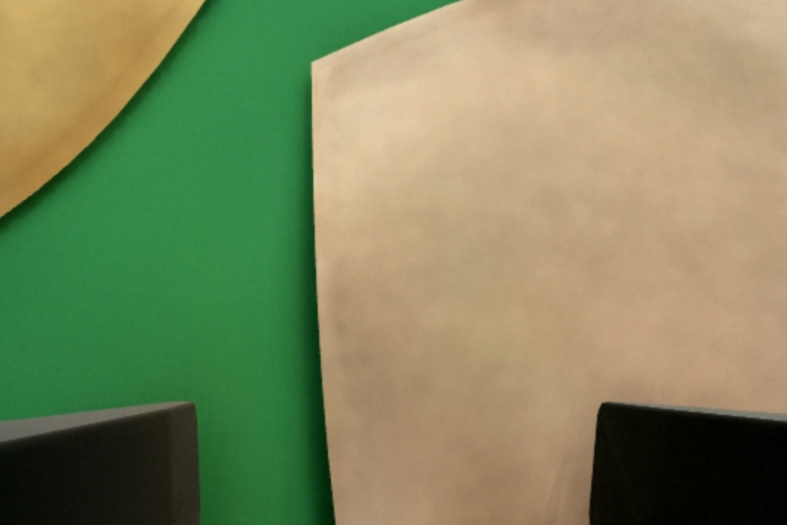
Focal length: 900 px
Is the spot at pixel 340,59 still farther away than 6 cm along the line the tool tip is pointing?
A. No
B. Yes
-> A. No
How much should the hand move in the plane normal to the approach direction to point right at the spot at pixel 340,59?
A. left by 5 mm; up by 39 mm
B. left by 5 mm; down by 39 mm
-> A. left by 5 mm; up by 39 mm
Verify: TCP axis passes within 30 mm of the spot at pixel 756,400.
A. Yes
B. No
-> B. No
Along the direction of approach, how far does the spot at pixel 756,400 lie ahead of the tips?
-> 12 mm
